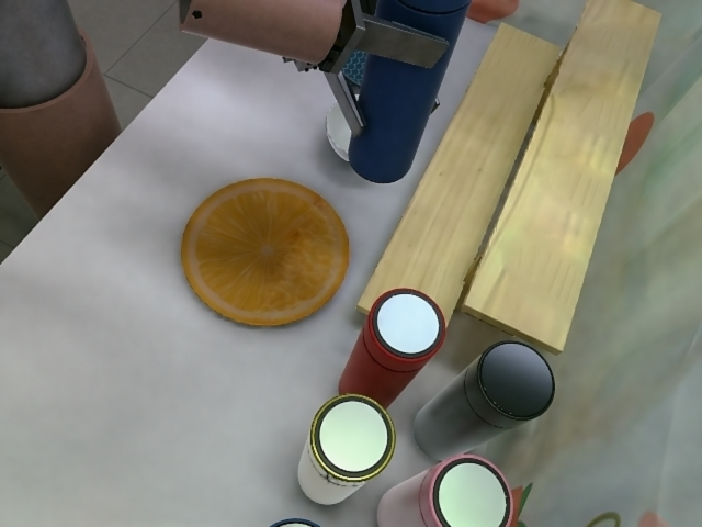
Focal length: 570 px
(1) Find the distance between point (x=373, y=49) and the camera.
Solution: about 14.5 inches
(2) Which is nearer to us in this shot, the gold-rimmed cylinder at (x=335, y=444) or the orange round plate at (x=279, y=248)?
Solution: the gold-rimmed cylinder
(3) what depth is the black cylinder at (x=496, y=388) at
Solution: about 17.4 inches
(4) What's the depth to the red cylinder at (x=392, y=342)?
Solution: about 17.8 inches
